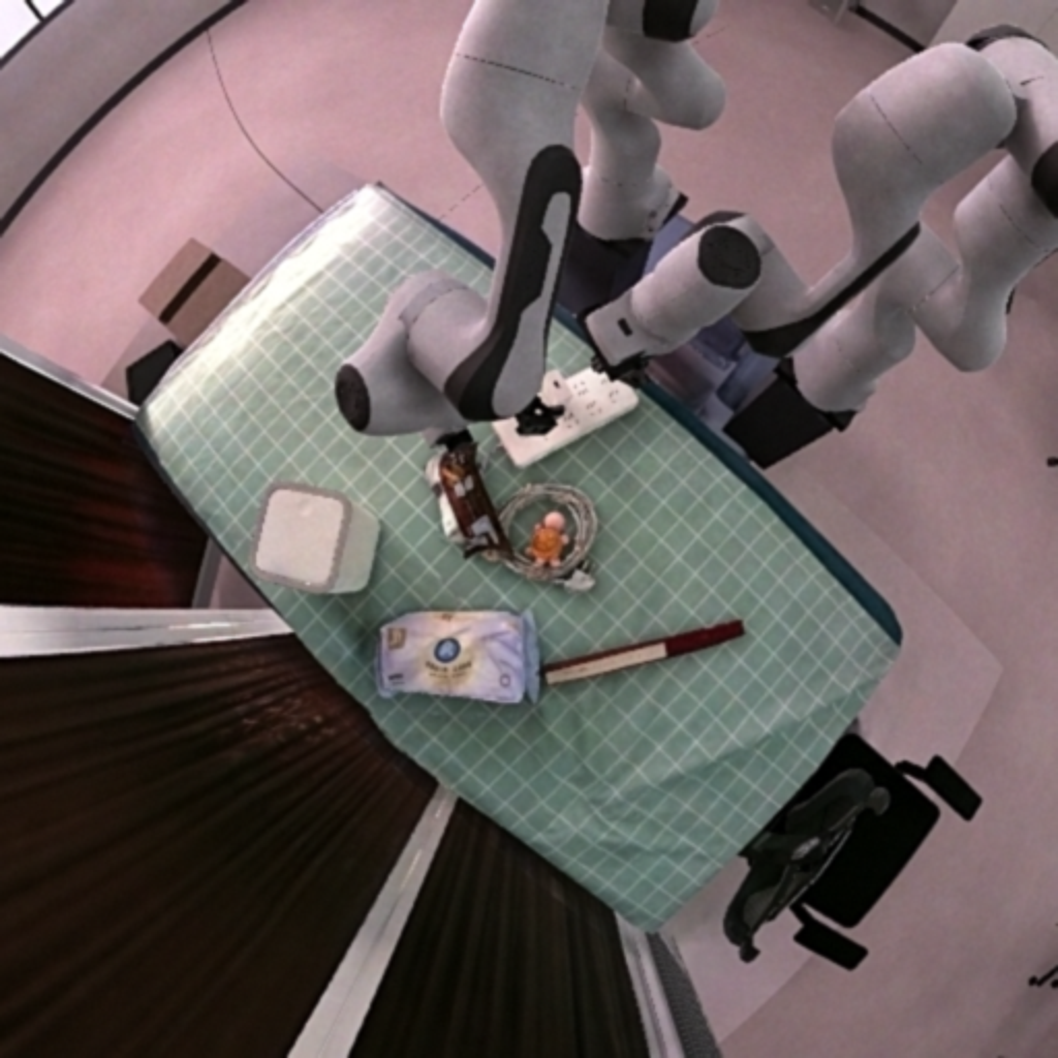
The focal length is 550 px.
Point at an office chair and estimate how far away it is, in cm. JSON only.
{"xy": [848, 844], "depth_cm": 101.1}
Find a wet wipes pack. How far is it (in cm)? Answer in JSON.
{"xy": [496, 649], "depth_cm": 77.6}
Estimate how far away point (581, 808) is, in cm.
79.5
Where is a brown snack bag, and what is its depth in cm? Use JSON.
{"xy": [449, 474], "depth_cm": 83.2}
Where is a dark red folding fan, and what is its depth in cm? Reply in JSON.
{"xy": [695, 643], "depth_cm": 81.6}
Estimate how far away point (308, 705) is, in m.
0.852
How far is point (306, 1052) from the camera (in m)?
0.244
